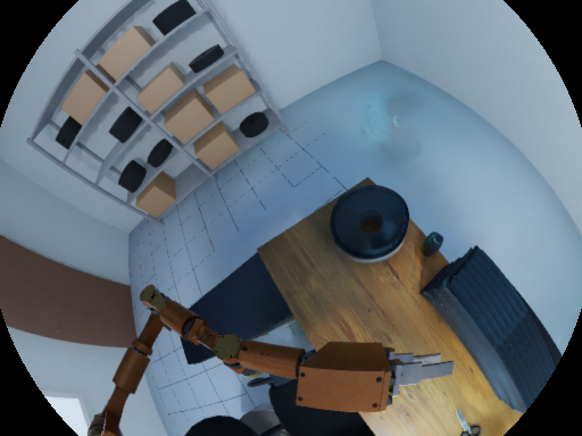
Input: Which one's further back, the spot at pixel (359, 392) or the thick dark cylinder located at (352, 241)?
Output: The thick dark cylinder located at (352, 241)
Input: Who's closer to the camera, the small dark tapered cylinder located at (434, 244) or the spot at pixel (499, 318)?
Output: The spot at pixel (499, 318)
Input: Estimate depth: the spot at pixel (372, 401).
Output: Roughly 12.1 cm
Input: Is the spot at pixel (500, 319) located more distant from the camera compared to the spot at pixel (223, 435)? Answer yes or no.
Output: No
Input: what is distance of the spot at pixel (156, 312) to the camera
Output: Roughly 43.5 cm
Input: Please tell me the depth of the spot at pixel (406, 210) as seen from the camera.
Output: Roughly 45.7 cm
